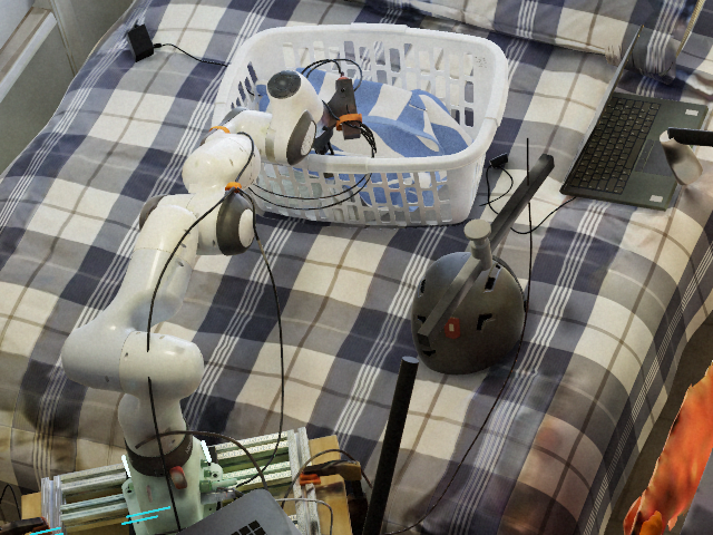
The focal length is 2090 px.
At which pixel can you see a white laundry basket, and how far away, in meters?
[464, 182], 4.293 meters

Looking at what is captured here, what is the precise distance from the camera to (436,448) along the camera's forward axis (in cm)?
399.6

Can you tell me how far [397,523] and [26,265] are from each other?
103.8cm

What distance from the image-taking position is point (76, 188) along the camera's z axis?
4593 millimetres

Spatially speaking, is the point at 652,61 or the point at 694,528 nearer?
the point at 694,528

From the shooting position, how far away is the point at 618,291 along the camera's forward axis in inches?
165.15

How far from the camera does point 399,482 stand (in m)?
3.98

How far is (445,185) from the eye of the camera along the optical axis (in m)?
4.50

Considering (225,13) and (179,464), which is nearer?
(179,464)

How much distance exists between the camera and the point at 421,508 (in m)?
3.94

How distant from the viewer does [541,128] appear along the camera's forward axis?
457.3cm

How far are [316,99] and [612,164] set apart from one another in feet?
2.29

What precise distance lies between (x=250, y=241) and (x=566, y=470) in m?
0.76

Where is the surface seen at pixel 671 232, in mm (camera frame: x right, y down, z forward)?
(651, -73, 4331)

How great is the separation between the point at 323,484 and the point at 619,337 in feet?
2.28

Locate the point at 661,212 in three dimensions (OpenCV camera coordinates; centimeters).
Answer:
(63.7, -11.5, 437.1)

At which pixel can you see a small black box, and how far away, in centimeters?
(140, 38), 492.7 centimeters

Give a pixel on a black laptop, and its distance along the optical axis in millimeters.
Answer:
[614, 137], 4512 millimeters

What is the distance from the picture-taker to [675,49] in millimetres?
4561

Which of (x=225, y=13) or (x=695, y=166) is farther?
(x=225, y=13)
